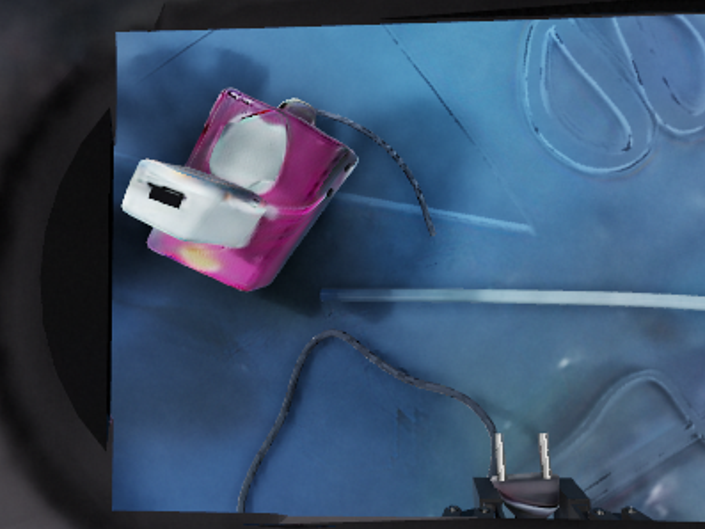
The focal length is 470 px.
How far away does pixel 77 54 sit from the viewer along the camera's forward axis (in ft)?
0.07

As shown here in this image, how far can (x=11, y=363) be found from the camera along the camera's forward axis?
2.1 centimetres

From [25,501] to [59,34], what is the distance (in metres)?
0.02

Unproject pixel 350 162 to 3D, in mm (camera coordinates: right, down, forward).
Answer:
(1, -57, 260)

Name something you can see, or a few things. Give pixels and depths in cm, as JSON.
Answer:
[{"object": "white plug adapter", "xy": [206, 212], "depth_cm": 19.5}, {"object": "whitish-grey rod", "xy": [675, 304], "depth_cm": 23.9}, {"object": "dark grey cord", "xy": [361, 348], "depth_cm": 26.1}]

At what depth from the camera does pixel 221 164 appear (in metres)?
0.25

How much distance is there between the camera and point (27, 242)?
21mm

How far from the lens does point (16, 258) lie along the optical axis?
0.02 m

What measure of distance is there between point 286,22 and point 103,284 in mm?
13

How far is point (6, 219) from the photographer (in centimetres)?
2.1

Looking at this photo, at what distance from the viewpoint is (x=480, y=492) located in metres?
0.17

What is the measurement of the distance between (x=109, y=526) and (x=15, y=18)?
0.064 feet

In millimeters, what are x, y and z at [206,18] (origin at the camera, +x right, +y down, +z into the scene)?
(-6, -11, 21)

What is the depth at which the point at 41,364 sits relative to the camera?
0.02 meters
